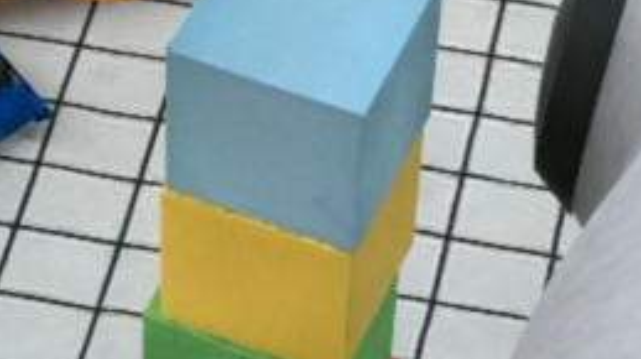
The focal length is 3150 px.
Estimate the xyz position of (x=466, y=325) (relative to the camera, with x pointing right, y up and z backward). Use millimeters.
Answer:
(64, -64, -1388)

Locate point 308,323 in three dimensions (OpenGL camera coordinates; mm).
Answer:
(-4, -50, -1093)

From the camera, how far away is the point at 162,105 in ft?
4.80

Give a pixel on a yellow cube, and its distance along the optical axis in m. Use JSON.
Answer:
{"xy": [214, 295], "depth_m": 1.104}

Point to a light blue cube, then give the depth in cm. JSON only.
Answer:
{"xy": [315, 33], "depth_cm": 102.7}

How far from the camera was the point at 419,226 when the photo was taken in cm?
142.3

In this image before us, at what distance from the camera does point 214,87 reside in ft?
3.36

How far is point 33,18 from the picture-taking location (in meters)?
1.50

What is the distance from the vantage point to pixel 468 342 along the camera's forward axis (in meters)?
1.38

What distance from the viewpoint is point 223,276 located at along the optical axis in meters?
1.09

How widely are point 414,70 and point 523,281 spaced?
36.7 centimetres

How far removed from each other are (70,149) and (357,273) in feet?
1.28

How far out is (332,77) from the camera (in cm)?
101.5

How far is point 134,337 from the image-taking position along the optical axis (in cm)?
137.5
